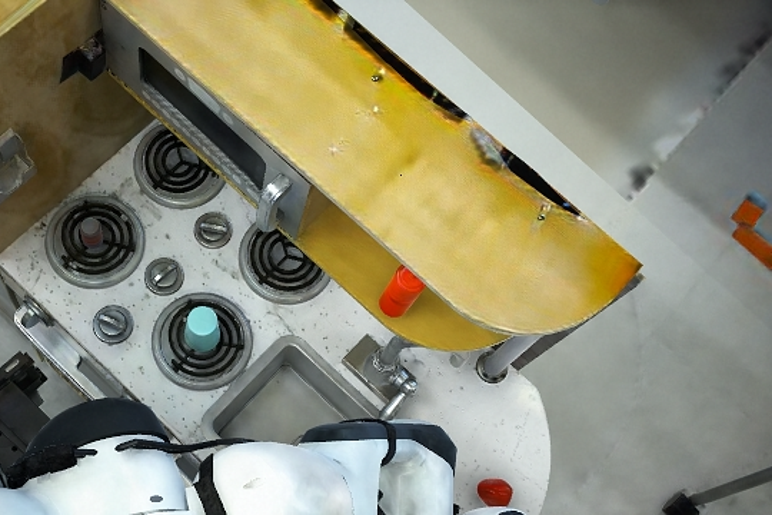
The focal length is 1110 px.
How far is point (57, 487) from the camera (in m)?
0.785
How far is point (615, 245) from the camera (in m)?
1.140
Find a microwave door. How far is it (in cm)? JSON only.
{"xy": [220, 129], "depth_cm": 123.7}
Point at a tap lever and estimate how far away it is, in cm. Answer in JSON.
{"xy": [398, 401], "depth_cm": 145.0}
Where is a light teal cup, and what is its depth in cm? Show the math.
Position in the image: (198, 332)
Edge pixels: (184, 329), (219, 329)
Apparent size = 219 - 184 = 35 px
True size ≈ 4.5 cm
Depth = focal length * true size / apparent size = 1110 * 4.5 / 35 = 142.7 cm
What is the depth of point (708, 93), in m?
2.370
